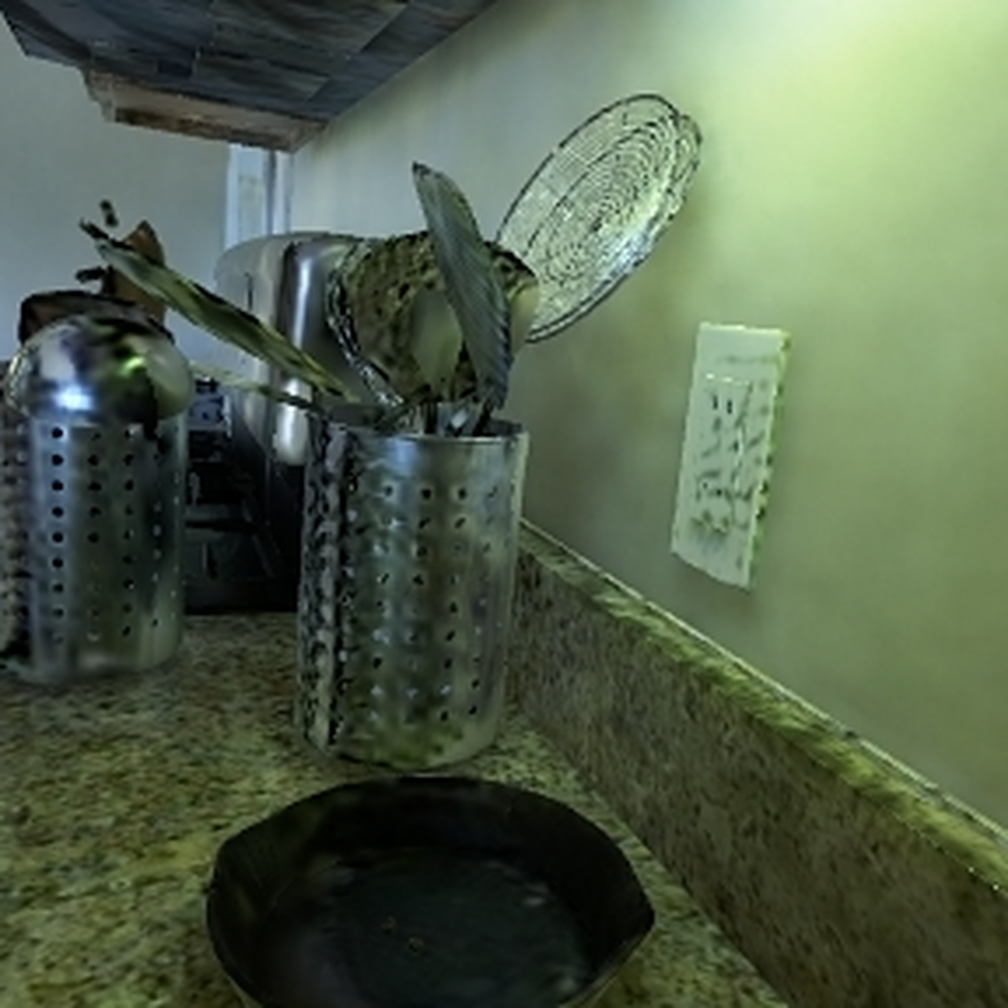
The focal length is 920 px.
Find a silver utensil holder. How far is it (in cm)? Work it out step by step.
Position in the image: (337, 719)
Opposite edges: (402, 766), (416, 434)
Apparent size = √((416 − 402)² + (766 − 434)²) = 332 px
Real size ≈ 17.5 cm
Distance from the camera = focal length × real size ÷ apparent size = 920 × 17.5 ÷ 332 = 48.5 cm
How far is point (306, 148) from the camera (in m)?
1.567
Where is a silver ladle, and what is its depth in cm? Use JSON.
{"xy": [47, 365], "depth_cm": 39.5}
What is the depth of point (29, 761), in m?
0.456
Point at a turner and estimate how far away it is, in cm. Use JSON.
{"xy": [439, 197], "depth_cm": 35.1}
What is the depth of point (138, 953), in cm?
33.5
